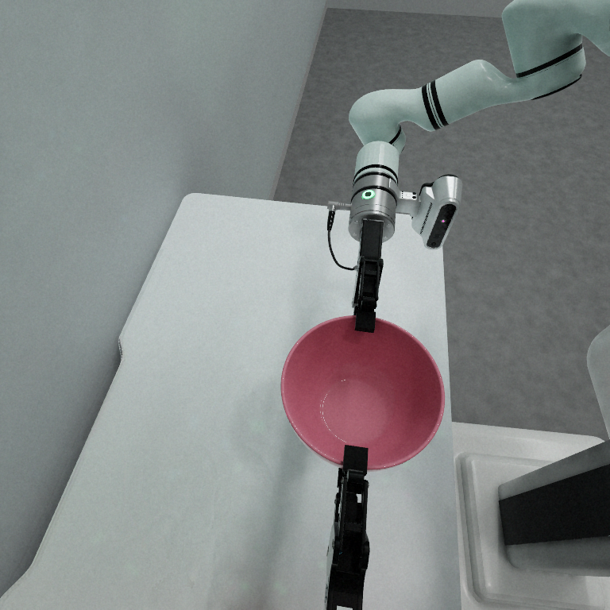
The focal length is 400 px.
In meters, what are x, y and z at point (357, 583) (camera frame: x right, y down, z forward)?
(0.036, 0.189, 0.269)

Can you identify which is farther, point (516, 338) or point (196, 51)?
point (516, 338)

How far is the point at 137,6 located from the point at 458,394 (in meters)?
1.419

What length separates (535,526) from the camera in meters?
0.765

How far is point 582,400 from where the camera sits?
1.436 metres

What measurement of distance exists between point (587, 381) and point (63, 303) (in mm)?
1690

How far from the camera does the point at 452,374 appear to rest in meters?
1.493

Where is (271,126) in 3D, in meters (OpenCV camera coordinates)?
(-0.151, -0.800, 1.779)

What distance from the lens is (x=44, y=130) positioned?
0.506 m

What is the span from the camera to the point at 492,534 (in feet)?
2.938

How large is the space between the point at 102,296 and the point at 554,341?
1.612 metres

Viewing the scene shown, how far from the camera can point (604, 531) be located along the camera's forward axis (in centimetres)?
58.6

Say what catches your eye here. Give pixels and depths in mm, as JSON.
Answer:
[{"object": "pink bowl", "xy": [397, 372], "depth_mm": 411}]

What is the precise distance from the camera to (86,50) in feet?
1.843

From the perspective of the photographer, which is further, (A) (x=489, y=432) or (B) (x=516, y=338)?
(B) (x=516, y=338)

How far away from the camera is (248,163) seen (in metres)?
1.475

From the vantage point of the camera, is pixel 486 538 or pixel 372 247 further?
pixel 486 538

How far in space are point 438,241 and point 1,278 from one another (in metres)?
0.539
